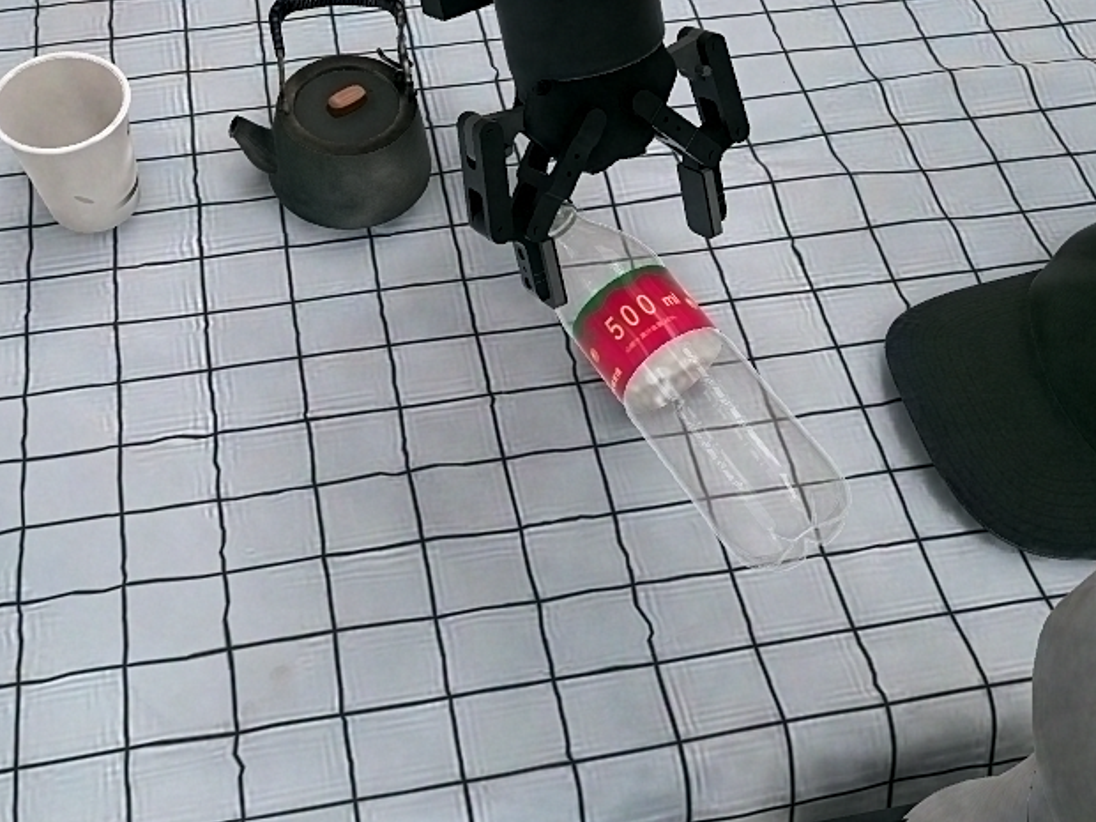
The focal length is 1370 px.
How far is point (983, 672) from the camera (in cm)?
61.7
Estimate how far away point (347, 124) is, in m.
0.763
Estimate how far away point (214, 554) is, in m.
0.657
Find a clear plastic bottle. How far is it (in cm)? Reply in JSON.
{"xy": [789, 490], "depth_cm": 61.0}
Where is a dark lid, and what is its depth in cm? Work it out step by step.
Pixel: (366, 96)
Opposite edges: (293, 106), (399, 106)
Apparent size = 399 − 293 = 106 px
True size ≈ 6.0 cm
Distance = focal length × true size ÷ apparent size = 1370 × 6.0 ÷ 106 = 77.5 cm
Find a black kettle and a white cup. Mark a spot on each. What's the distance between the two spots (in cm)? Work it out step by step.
Black kettle: pixel (303, 174), depth ≈ 76.3 cm
White cup: pixel (89, 126), depth ≈ 78.8 cm
Gap across the image ≈ 12.9 cm
Depth gap = 78.8 − 76.3 = 2.5 cm
Distance = √(gap across the image² + depth gap²) = √(12.9² + 2.5²) = 13.1 cm
